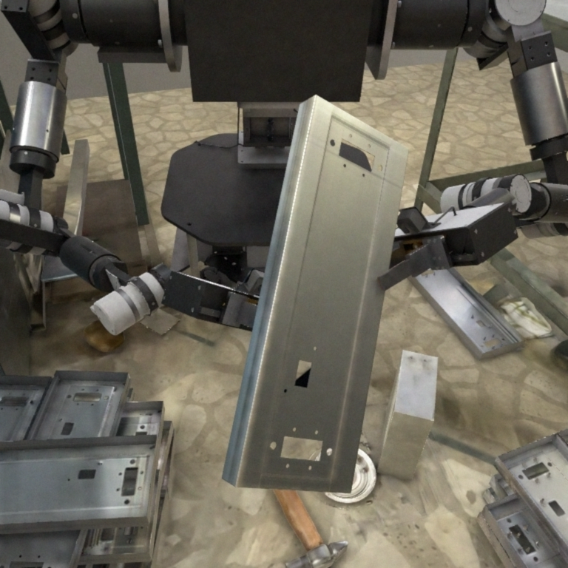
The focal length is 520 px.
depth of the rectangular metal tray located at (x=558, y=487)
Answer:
36.6 in
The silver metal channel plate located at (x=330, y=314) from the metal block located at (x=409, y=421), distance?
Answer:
19.5 in
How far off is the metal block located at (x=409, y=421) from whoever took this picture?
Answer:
36.7 in
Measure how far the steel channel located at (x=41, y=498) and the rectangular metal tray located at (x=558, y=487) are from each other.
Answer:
34.1 in
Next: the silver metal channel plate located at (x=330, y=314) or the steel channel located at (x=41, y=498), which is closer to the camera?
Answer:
the silver metal channel plate
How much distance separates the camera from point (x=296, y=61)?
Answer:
38.5 in
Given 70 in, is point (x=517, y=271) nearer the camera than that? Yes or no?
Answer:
yes
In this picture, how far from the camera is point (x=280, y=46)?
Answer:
37.8 in
